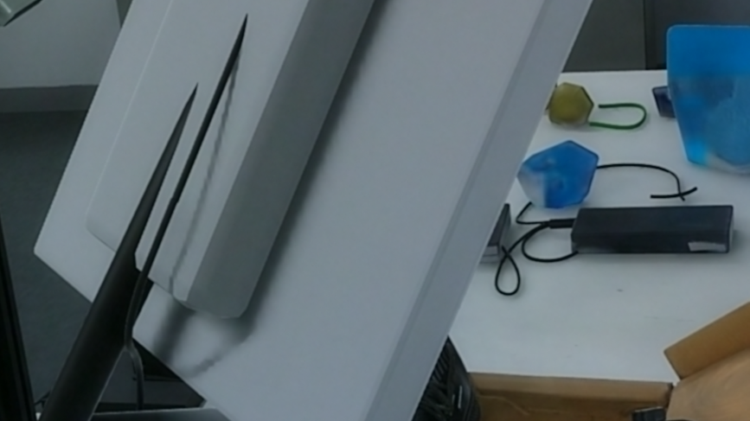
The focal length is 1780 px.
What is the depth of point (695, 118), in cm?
252.0
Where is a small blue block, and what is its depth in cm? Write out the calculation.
Position in the image: (555, 186)
Edge pixels: (523, 191), (598, 162)
Span in pixels = √((598 - 523)² + (191 - 162)²) = 80 px
Physical span ≈ 11.1 cm
Depth = focal length × physical span / span in pixels = 1780 × 11.1 / 80 = 247.0 cm
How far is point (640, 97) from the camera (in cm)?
284.2
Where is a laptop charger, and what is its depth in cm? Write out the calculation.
Position in the image: (674, 227)
Edge pixels: (571, 231), (733, 228)
Span in pixels = √((733 - 571)² + (231 - 228)²) = 162 px
Physical span ≈ 20.3 cm
Depth = focal length × physical span / span in pixels = 1780 × 20.3 / 162 = 223.0 cm
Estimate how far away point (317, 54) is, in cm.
75.1
